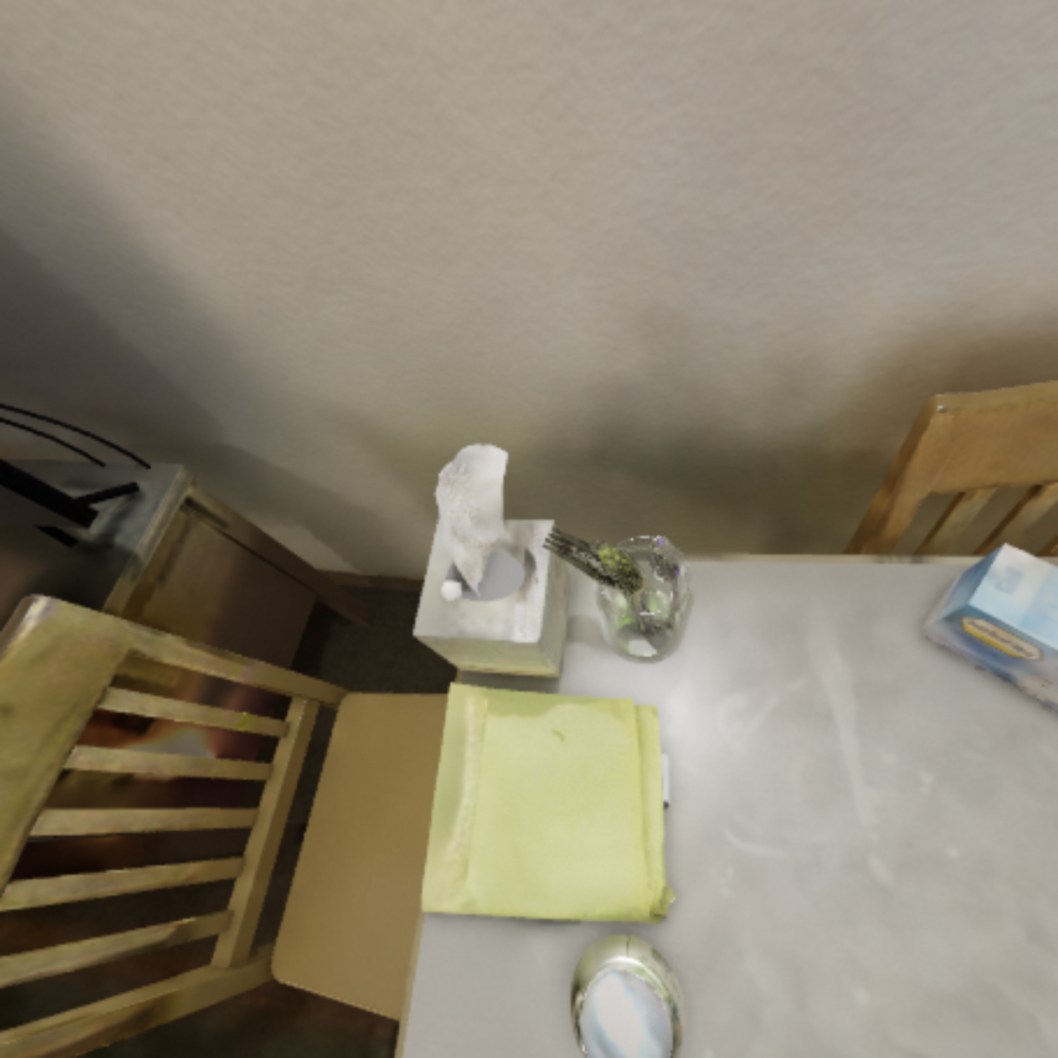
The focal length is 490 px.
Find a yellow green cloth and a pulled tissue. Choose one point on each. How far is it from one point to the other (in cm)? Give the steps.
Yellow green cloth: at (532, 810), depth ≈ 42.9 cm
Pulled tissue: at (476, 504), depth ≈ 40.2 cm
Difference in the image plane ≈ 26.8 cm
Depth difference = 42.9 - 40.2 = 2.7 cm
Total distance = √(difference in the image plane² + depth difference²) = √(26.8² + 2.7²) = 26.9 cm
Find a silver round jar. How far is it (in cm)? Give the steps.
Position in the image: (627, 1012)
Opposite edges: (580, 1027), (670, 1027)
Size in the image = 670 - 580 = 90 px
Real size ≈ 6.0 cm
Depth = focal length × real size / size in the image = 490 × 6.0 / 90 = 32.7 cm
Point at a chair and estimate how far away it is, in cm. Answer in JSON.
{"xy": [5, 701], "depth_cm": 47.7}
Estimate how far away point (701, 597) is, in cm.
51.2
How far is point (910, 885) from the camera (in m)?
0.382
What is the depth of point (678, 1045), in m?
0.335
